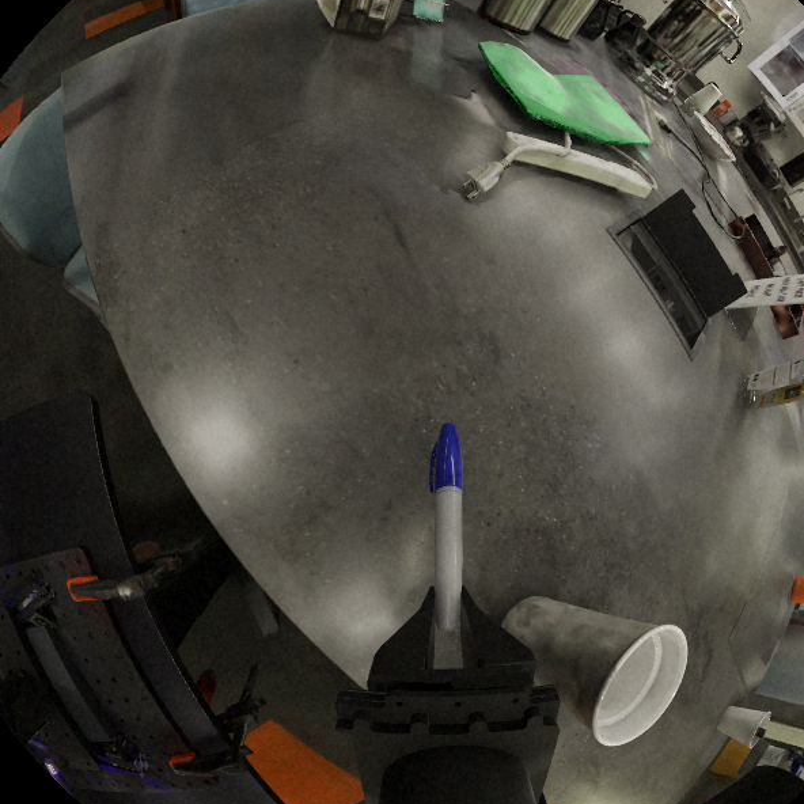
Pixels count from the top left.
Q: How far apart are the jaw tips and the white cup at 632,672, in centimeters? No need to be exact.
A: Approximately 17 centimeters.
